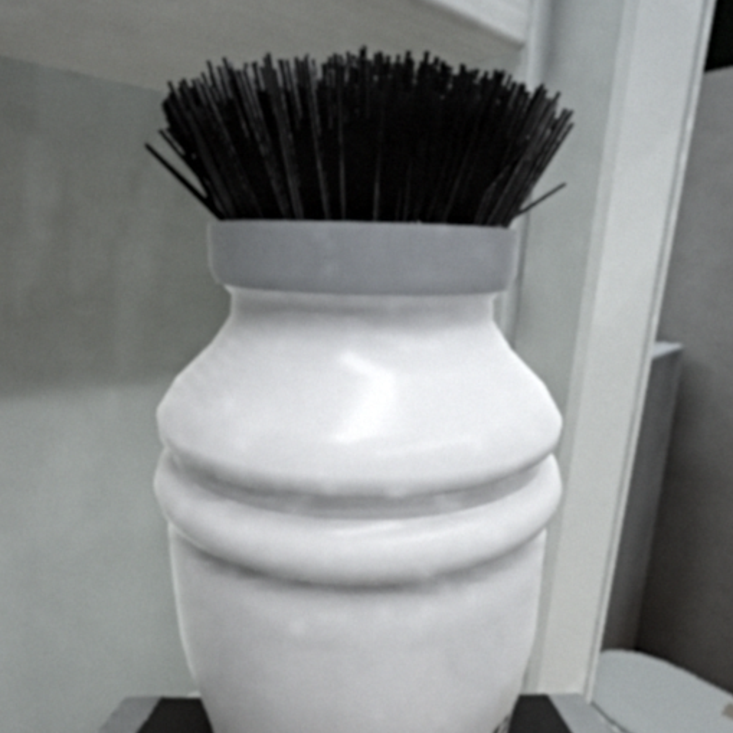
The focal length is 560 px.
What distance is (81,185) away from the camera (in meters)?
0.152

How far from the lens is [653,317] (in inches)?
5.25

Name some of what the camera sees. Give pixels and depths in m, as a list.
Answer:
- white facial cleanser [297,484]: 0.038 m

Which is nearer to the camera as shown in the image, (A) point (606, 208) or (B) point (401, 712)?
(B) point (401, 712)

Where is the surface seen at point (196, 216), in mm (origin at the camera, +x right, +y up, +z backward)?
(-51, 45, -173)

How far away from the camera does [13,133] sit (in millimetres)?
141

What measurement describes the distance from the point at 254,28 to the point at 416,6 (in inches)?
1.28

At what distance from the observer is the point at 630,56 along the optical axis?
10.4cm

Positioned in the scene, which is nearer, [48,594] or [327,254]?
[327,254]

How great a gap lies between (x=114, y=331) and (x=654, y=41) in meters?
0.147

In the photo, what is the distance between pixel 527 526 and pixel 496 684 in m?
0.015

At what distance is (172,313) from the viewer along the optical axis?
173 mm

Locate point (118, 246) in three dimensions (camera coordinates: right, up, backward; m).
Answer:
(-0.070, 0.033, -0.160)

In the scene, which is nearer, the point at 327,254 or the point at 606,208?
the point at 327,254

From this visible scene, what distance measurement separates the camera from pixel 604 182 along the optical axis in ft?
0.356

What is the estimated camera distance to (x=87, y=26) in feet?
0.373

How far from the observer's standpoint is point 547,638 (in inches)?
5.09
